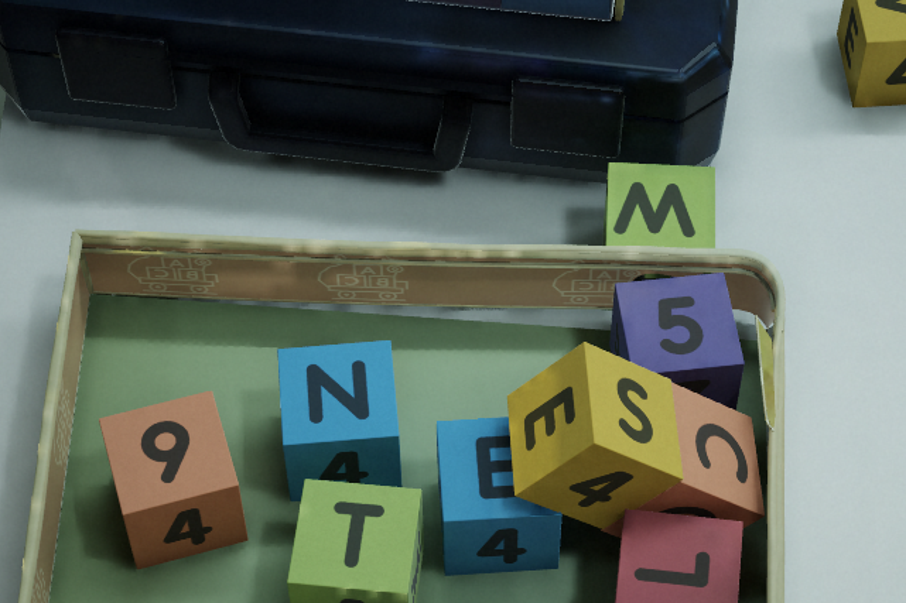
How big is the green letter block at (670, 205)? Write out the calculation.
Real size: about 5.0 cm
Edge pixels: (605, 203), (714, 207)
Size in pixels = sqrt((714 - 605)^2 + (207 - 203)^2) = 109 px
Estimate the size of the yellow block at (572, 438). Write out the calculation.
Real size: about 6.9 cm
Edge pixels: (510, 446), (676, 425)
Size in pixels = sqrt((676 - 510)^2 + (446 - 425)^2) = 167 px
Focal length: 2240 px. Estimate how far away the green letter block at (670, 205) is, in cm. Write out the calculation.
Depth = focal length * real size / size in pixels = 2240 * 5.0 / 109 = 102.8 cm
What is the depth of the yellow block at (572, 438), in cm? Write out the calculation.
Depth = focal length * real size / size in pixels = 2240 * 6.9 / 167 = 92.6 cm
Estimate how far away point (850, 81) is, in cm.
111.6
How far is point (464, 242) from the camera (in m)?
1.065
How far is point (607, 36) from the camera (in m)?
1.022
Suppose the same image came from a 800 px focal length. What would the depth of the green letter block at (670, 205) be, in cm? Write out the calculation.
Depth = focal length * real size / size in pixels = 800 * 5.0 / 109 = 36.7 cm
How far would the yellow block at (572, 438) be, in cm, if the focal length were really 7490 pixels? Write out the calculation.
Depth = focal length * real size / size in pixels = 7490 * 6.9 / 167 = 309.5 cm
